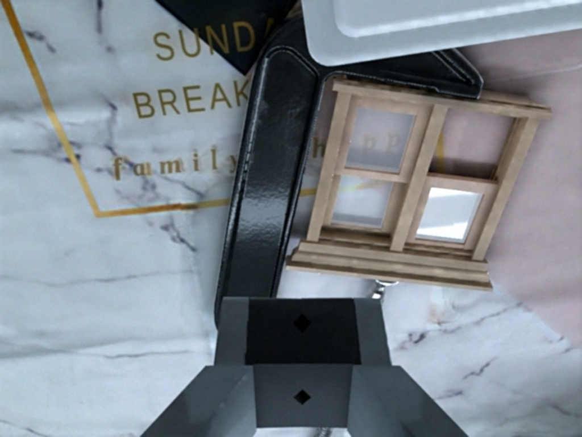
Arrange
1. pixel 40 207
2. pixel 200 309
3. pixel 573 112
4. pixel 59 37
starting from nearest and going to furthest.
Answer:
pixel 59 37 → pixel 573 112 → pixel 40 207 → pixel 200 309

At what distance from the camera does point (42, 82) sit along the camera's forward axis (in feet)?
1.319

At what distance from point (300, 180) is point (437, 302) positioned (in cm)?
17.5

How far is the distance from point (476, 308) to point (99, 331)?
1.042ft

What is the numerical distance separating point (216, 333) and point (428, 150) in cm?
24.1

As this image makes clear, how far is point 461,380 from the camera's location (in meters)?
0.567

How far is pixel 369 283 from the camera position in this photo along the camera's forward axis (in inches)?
19.70

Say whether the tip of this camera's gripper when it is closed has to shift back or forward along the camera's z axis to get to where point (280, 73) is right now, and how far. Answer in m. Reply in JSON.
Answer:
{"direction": "forward", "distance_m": 0.263}

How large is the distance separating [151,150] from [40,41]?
0.319ft

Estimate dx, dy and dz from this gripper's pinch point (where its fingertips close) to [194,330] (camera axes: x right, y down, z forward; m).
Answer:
(-0.084, 0.076, 0.407)

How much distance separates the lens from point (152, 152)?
43.2 centimetres

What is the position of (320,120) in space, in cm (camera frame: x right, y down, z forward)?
(2.0, -6.6, 41.9)

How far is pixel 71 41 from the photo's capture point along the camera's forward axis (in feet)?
1.271

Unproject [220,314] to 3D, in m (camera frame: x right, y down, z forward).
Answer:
(-0.012, 0.017, 0.109)

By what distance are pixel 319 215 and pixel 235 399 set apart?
0.346 meters

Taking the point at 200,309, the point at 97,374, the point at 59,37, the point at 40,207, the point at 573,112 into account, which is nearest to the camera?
the point at 59,37

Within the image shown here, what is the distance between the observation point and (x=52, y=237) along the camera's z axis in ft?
1.547

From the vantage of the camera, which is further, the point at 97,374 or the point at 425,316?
the point at 97,374

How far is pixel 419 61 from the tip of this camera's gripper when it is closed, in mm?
294

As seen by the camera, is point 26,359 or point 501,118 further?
point 26,359

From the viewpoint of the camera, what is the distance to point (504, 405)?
588 mm

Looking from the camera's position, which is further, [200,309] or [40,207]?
[200,309]

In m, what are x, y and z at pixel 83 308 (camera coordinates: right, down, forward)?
(-0.171, 0.074, 0.513)

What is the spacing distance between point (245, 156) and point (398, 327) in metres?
0.215

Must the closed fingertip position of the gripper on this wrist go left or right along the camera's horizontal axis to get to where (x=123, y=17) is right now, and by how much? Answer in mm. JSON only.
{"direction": "left", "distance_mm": 104}

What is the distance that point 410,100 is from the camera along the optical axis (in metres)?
0.394

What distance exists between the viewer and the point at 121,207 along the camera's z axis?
45.7 cm
